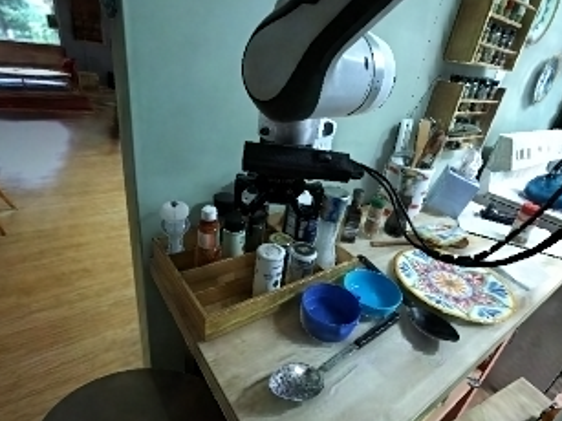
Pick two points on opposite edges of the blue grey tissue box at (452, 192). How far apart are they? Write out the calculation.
True span ≈ 13.0 cm
Edges: (435, 180), (468, 203)
Apparent span = sqrt((468 - 435)^2 + (203 - 180)^2) = 40 px
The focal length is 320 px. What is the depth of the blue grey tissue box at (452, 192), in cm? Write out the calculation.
Distance = focal length * true span / apparent span = 320 * 13.0 / 40 = 104.0 cm
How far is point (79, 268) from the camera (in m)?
1.975
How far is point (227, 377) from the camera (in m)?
0.473
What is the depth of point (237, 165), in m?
0.736
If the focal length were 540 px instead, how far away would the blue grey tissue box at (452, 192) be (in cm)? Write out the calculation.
Distance = focal length * true span / apparent span = 540 * 13.0 / 40 = 175.5 cm
